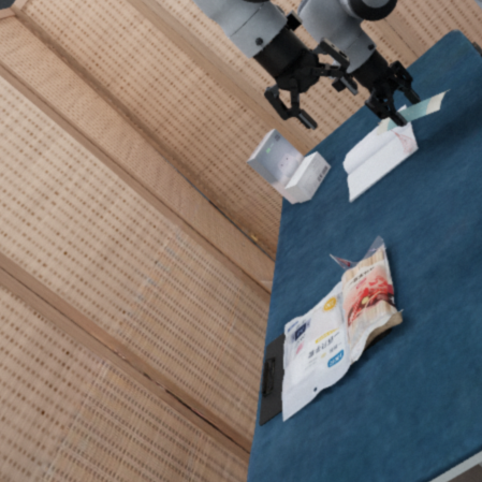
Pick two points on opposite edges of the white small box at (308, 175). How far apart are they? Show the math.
Actual size: about 14.1 cm
Edge pixels: (294, 198), (321, 157)
Size in pixels = sqrt((321 - 294)^2 + (198 - 157)^2) = 49 px
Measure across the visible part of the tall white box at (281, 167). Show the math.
Actual size: about 12.4 cm
Edge pixels: (269, 182), (297, 151)
Size in pixels = sqrt((297 - 269)^2 + (182 - 151)^2) = 42 px
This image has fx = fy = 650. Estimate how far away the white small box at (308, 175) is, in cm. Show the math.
Depth = focal length * actual size / size in pixels = 650 * 14.1 / 49 = 187.0 cm
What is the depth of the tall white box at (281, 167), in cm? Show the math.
Depth = focal length * actual size / size in pixels = 650 * 12.4 / 42 = 191.9 cm
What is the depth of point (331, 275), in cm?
140.6
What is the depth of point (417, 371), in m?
0.97
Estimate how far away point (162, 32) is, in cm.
230.0
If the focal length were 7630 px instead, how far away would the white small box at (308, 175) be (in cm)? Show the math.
Depth = focal length * actual size / size in pixels = 7630 * 14.1 / 49 = 2195.6 cm
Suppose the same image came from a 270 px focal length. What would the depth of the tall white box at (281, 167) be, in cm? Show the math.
Depth = focal length * actual size / size in pixels = 270 * 12.4 / 42 = 79.7 cm
